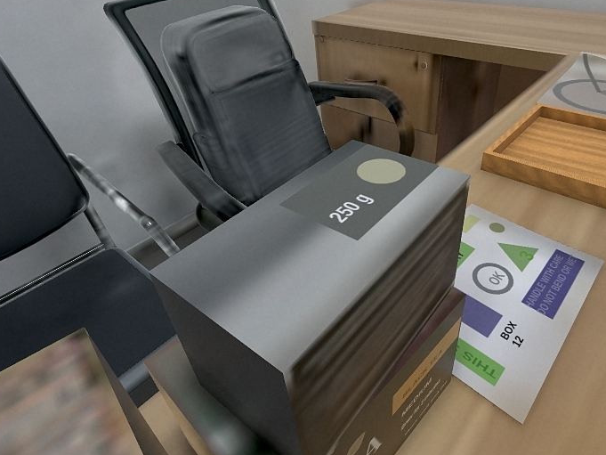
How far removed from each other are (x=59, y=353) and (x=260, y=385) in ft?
0.262

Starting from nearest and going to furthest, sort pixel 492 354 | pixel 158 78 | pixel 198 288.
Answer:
pixel 198 288, pixel 492 354, pixel 158 78

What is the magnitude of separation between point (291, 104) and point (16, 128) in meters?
0.603

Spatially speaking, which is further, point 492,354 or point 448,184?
point 492,354

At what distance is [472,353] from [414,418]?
7.7cm

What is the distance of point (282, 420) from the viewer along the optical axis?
0.150 metres

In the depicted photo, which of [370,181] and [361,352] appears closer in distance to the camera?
[361,352]

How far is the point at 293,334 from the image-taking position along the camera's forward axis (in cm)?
13.4

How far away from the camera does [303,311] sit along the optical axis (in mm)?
141

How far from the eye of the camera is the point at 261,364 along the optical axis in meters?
0.133

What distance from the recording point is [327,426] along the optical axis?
0.165 meters

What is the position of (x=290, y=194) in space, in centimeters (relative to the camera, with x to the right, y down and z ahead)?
(-0.5, -1.6, 19.7)

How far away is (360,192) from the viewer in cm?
19.2

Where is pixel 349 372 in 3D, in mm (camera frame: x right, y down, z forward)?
(19, 57, 163)

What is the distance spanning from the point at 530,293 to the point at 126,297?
89.1 cm

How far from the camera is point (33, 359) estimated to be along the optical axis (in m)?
0.166

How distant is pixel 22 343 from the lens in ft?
3.046
